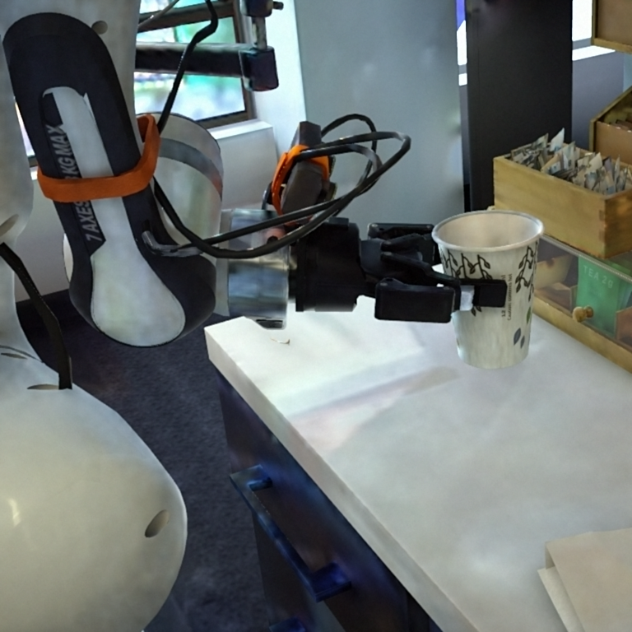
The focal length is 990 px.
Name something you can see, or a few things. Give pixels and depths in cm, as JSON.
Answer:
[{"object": "paper cup", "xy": [464, 241], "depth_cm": 84.5}]

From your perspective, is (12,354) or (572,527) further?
(572,527)

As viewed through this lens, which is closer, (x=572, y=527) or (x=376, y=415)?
(x=572, y=527)

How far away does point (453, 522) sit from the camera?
77.0cm

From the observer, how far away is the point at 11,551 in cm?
34.9

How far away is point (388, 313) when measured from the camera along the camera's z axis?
0.758 m

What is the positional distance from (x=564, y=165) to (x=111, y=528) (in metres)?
0.758

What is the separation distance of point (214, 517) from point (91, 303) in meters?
1.641

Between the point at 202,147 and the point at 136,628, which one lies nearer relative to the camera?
the point at 136,628

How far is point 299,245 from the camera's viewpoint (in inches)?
30.60

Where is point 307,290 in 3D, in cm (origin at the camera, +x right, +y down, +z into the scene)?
(-0.7, -2.1, 78.7)

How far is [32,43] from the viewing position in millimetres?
533

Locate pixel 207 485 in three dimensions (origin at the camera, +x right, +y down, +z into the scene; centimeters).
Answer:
(-25.6, 39.9, 234.9)

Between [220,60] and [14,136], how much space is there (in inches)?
23.93

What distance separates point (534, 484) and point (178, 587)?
1378 mm

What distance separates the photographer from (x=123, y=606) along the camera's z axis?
14.60 inches

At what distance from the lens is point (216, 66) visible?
3.194ft

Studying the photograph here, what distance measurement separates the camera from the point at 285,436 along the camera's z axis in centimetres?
95.1
